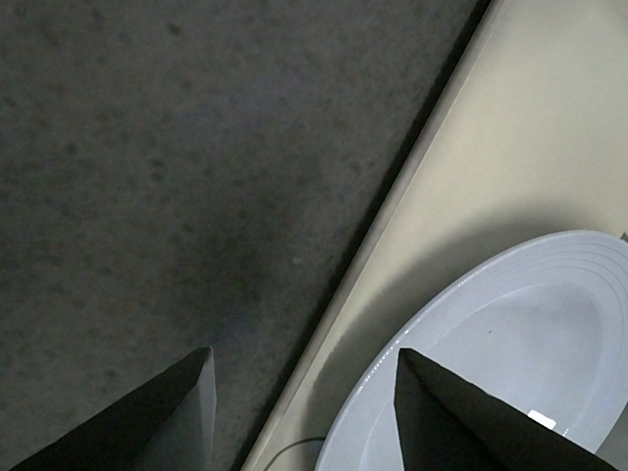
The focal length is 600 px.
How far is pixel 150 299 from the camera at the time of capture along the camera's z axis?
224 millimetres

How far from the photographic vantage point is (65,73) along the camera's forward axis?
0.18m

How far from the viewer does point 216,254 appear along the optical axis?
230 millimetres

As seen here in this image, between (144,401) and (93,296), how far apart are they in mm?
164

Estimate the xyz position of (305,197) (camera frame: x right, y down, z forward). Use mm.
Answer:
(-4, -15, 239)

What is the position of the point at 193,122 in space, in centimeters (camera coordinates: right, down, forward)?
(-4.1, -3.9, 20.3)

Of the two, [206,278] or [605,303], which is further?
[605,303]

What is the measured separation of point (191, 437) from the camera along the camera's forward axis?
0.07 meters

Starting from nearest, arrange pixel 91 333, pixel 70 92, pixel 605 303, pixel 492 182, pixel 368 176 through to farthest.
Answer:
pixel 70 92, pixel 91 333, pixel 368 176, pixel 492 182, pixel 605 303

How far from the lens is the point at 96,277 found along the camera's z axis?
209mm

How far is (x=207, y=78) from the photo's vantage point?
20.0 cm

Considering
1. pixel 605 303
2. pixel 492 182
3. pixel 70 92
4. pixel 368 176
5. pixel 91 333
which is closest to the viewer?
pixel 70 92

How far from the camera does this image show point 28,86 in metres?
0.17

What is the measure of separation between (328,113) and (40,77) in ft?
0.33

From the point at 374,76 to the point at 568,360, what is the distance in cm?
22.2

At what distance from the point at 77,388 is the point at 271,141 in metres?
0.12

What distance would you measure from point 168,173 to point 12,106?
0.174 feet

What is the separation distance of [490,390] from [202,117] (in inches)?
9.53

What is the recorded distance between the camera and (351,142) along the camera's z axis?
0.785ft

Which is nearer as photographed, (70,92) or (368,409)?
(70,92)

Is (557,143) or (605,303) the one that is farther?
(605,303)

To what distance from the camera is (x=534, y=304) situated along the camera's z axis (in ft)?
1.07

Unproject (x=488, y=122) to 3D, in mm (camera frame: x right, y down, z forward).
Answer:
(77, -49, 267)
